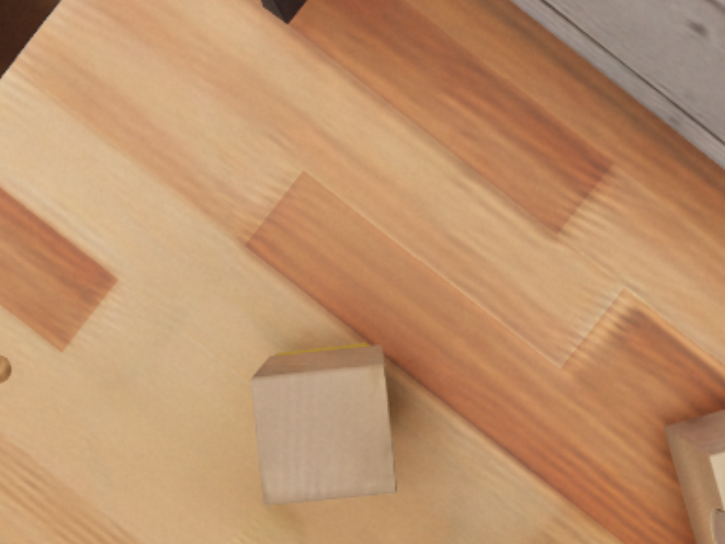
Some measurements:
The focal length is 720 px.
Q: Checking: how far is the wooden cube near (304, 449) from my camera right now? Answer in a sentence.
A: The distance from the camera to the wooden cube near (304, 449) is 0.158 m.
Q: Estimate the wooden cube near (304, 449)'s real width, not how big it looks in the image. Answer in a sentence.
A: The real-world width of the wooden cube near (304, 449) is close to 0.030 m.
